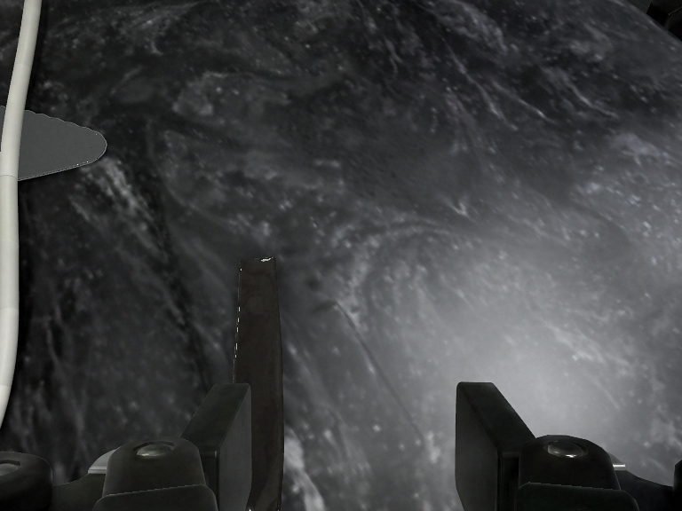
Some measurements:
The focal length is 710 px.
**Question:** In this picture, how far from the camera is point <277, 293>?
a: 19 centimetres b: 31 centimetres c: 12 centimetres
**Answer:** b: 31 centimetres

**Question:** Which object lies further away from the lens, point <566, 224> or point <3, 504>?
a: point <3, 504> b: point <566, 224>
**Answer:** b: point <566, 224>

**Question:** Which is closer to the camera if you compare point <392, 462> and point <533, 440>?
a: point <392, 462> b: point <533, 440>
**Answer:** b: point <533, 440>

**Question:** How far is point <549, 97> from me, looking through this camera?
a: 60 centimetres b: 99 centimetres c: 21 centimetres d: 36 centimetres
**Answer:** d: 36 centimetres

**Question:** Find the distance between point <88, 318> and the camera.
a: 32 centimetres b: 52 centimetres
**Answer:** a: 32 centimetres

**Question:** Not the pixel distance, the real one: how far is point <277, 293> from point <3, 504>?
a: 11 centimetres b: 23 centimetres
**Answer:** b: 23 centimetres

**Question:** Could you work out the distance between point <533, 440> and point <392, 462>?
a: 74 centimetres b: 38 centimetres c: 19 centimetres
**Answer:** c: 19 centimetres

